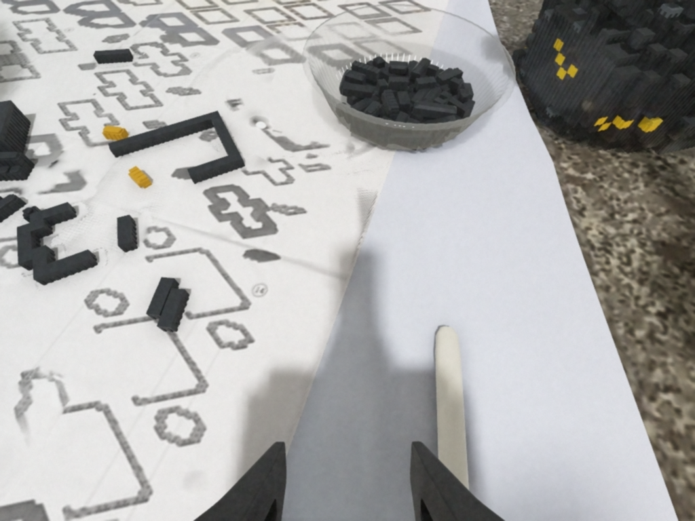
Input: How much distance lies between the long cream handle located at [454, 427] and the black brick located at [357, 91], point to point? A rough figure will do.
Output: Around 23 cm
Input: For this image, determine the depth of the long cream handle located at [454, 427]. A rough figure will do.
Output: Around 15 cm
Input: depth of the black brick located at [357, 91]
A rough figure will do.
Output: Around 26 cm
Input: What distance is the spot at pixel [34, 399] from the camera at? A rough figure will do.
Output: Around 17 cm
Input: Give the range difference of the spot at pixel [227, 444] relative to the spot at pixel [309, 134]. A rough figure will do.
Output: Around -11 cm
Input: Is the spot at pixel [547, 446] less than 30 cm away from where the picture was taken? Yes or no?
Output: Yes
